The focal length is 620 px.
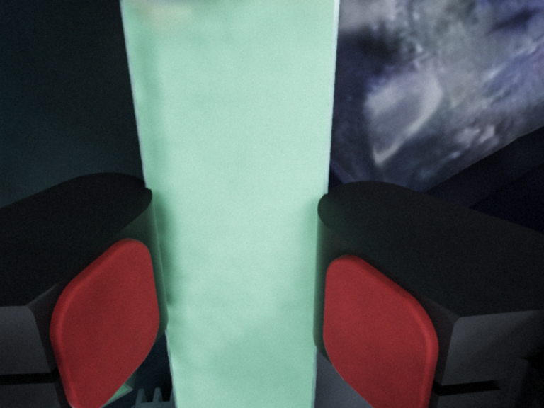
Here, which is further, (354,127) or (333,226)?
(354,127)

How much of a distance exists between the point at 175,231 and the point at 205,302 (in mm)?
24

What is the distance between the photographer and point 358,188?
5.68 inches

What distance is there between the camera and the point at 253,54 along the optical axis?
0.124 metres

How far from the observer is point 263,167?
13.9 centimetres

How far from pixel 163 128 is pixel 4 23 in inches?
6.66

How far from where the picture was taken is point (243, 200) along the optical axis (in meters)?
0.144

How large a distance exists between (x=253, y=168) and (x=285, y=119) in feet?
0.047

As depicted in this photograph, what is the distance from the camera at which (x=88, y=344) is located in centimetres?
12.6

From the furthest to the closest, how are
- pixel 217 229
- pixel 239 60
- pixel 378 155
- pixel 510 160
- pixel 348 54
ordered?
pixel 510 160
pixel 378 155
pixel 348 54
pixel 217 229
pixel 239 60

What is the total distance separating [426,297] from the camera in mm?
113

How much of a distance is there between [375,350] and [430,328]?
18mm

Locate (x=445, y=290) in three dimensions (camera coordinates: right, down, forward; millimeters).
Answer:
(32, 16, 114)

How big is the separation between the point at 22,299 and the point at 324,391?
0.314 m

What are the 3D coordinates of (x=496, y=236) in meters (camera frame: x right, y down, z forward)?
(0.046, 0.007, 0.128)

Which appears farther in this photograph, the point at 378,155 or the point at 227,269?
the point at 378,155

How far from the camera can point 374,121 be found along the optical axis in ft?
0.836

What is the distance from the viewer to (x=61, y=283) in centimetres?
11.8

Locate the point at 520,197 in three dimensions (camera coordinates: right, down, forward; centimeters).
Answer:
(12.0, -0.3, 30.0)

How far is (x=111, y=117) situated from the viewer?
290 mm

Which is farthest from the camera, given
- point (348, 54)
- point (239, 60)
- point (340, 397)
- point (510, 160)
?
point (340, 397)

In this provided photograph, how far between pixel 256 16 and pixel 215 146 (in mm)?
30
